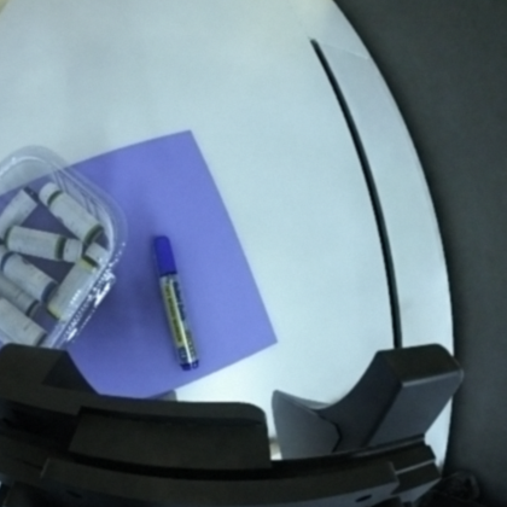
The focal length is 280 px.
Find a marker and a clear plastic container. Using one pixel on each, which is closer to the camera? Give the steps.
Marker: at (186, 334), depth ≈ 25.3 cm
Clear plastic container: at (4, 260), depth ≈ 17.8 cm
Depths: 17.8 < 25.3
Closer to the camera: clear plastic container
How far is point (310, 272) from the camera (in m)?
0.316
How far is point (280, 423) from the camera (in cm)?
12.7
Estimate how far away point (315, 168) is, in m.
0.336
